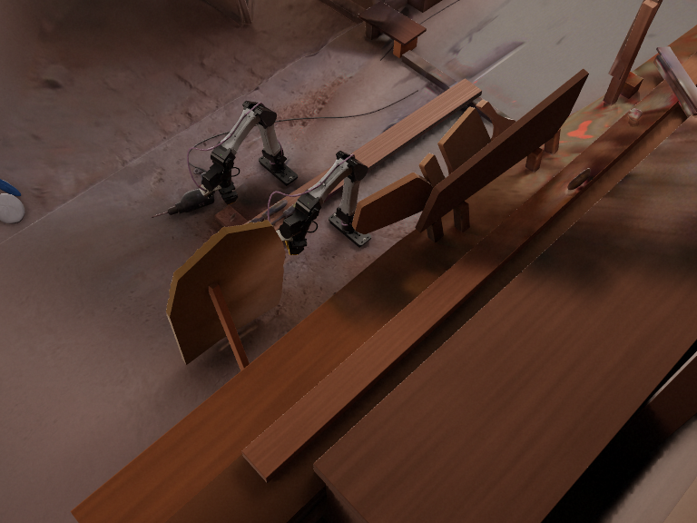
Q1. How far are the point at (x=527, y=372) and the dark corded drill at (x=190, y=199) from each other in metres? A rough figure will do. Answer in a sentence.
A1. The point at (x=527, y=372) and the dark corded drill at (x=190, y=199) sit about 1.6 metres from each other.

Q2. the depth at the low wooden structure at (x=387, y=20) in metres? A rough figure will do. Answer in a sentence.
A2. The distance between the lens and the low wooden structure at (x=387, y=20) is 3.5 metres.

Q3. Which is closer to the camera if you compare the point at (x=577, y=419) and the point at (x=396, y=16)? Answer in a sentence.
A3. Of the point at (x=396, y=16) and the point at (x=577, y=419), the one nearer the lens is the point at (x=577, y=419).

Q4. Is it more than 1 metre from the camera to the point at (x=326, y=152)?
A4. Yes

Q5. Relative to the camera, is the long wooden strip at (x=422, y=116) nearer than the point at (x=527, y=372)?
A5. No

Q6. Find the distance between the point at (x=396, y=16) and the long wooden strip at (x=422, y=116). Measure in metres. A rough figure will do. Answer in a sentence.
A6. The real-world distance between the point at (x=396, y=16) and the long wooden strip at (x=422, y=116) is approximately 0.7 metres.

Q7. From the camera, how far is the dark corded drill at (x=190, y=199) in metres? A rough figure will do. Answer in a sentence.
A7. Relative to the camera, the dark corded drill at (x=190, y=199) sits at a depth of 2.9 metres.

